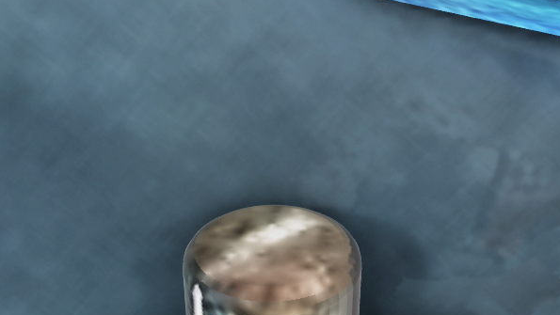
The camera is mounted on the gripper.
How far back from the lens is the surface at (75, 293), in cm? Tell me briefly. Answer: Roughly 16.8cm.
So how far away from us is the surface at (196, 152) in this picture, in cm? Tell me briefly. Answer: Roughly 14.7cm.
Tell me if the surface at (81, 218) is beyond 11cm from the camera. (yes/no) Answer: Yes
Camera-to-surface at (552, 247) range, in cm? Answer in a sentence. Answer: It's about 15.9cm away.
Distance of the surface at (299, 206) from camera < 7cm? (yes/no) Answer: No
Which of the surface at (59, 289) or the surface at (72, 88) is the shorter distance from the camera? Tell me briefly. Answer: Closer: the surface at (72, 88)
